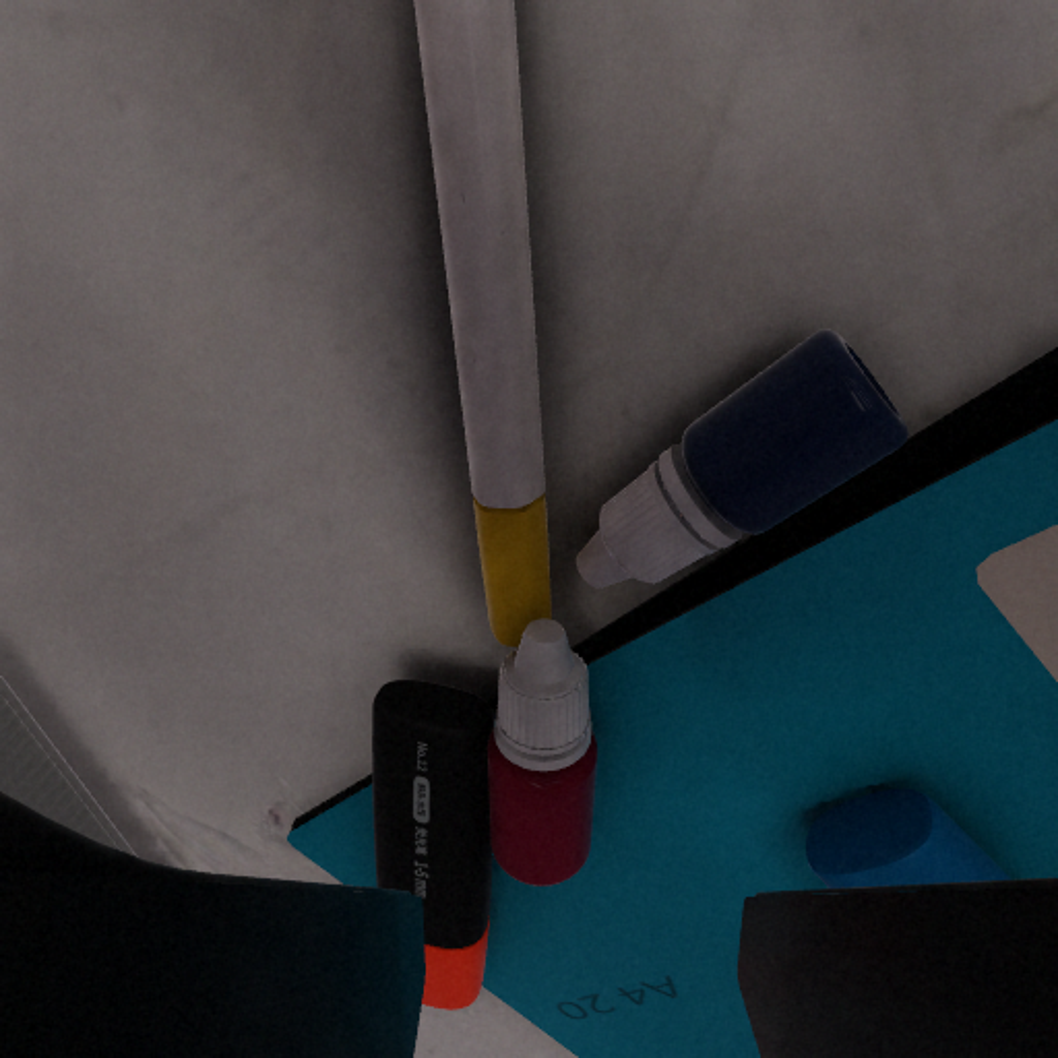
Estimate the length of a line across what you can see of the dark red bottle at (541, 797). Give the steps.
Actual size ≈ 2.0 cm
Edge pixels: (490, 797), (594, 797)
Size in pixels = 594 - 490 = 104 px
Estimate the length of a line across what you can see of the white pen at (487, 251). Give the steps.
Actual size ≈ 1.2 cm
Edge pixels: (444, 256), (528, 248)
Size in pixels = √((528 - 444)² + (256 - 248)²) = 84 px
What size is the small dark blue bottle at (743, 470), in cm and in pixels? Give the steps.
Actual size ≈ 3.5 cm
Edge pixels: (671, 522), (874, 378)
Size in pixels = √((874 - 671)² + (522 - 378)²) = 249 px
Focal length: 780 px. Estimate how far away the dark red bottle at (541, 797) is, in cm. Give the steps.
Depth = focal length · actual size / size in pixels = 780 · 2.0 / 104 = 15.0 cm
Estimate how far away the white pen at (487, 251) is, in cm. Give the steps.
Depth = focal length · actual size / size in pixels = 780 · 1.2 / 84 = 11.1 cm
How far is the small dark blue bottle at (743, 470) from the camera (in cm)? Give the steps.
Depth = focal length · actual size / size in pixels = 780 · 3.5 / 249 = 11.0 cm
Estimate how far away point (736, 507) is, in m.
0.12
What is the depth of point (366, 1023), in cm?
6.1
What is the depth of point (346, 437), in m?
0.14
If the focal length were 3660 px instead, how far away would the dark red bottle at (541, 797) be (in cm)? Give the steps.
Depth = focal length · actual size / size in pixels = 3660 · 2.0 / 104 = 70.4 cm
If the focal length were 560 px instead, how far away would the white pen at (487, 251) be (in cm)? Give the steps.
Depth = focal length · actual size / size in pixels = 560 · 1.2 / 84 = 8.0 cm
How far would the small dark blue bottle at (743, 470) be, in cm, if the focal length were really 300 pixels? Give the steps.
Depth = focal length · actual size / size in pixels = 300 · 3.5 / 249 = 4.2 cm
